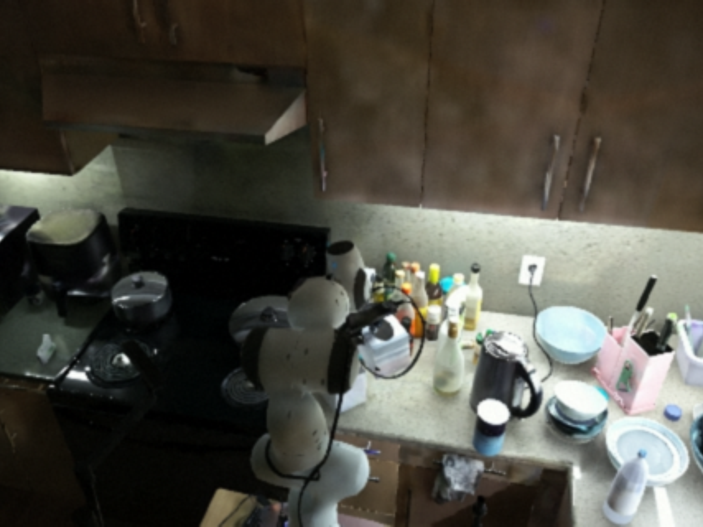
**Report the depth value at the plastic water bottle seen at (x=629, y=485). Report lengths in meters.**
1.53 m

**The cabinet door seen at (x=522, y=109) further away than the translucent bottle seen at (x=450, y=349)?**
no

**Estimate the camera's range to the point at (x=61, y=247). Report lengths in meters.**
2.15 m

